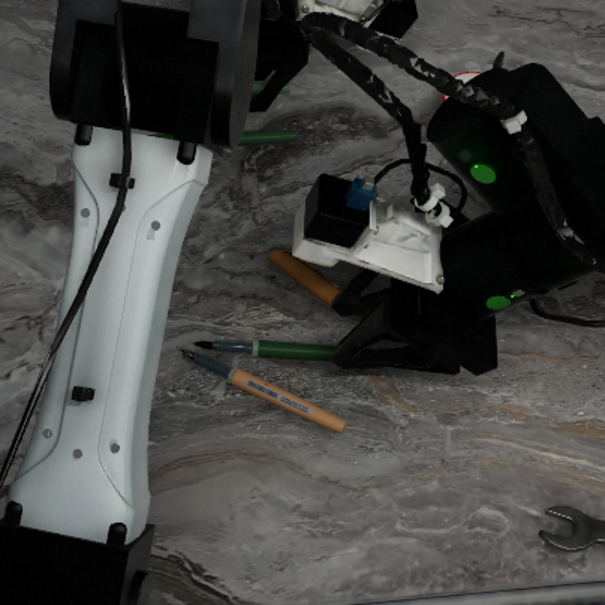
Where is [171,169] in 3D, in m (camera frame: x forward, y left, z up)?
(0.598, 0.062, 0.063)

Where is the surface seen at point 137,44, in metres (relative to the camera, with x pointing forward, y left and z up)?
(0.595, 0.079, 0.123)

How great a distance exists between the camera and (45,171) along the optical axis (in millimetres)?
938

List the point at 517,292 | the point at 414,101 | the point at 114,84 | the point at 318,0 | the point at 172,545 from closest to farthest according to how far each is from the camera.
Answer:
the point at 114,84, the point at 517,292, the point at 172,545, the point at 318,0, the point at 414,101

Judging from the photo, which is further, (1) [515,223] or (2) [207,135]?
(1) [515,223]

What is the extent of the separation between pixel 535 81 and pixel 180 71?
0.189m

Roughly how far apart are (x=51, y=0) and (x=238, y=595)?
0.542 metres

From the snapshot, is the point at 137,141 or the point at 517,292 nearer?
the point at 137,141

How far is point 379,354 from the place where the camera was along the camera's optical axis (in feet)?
2.630

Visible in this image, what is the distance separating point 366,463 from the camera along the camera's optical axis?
0.810m

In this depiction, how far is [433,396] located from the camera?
2.753ft

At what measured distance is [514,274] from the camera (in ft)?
2.352

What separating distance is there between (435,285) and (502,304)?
0.042 meters

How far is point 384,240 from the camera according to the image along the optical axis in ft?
2.401

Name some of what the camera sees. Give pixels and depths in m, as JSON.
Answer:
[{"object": "orange pen cap", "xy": [285, 258], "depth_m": 0.883}, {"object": "green pen", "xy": [265, 349], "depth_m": 0.842}, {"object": "grey spanner", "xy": [587, 530], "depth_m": 0.782}, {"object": "light orange pen", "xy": [238, 375], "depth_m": 0.829}]

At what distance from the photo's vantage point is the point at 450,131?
0.674 metres

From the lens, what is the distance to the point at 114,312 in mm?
601

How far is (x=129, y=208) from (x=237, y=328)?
274 mm
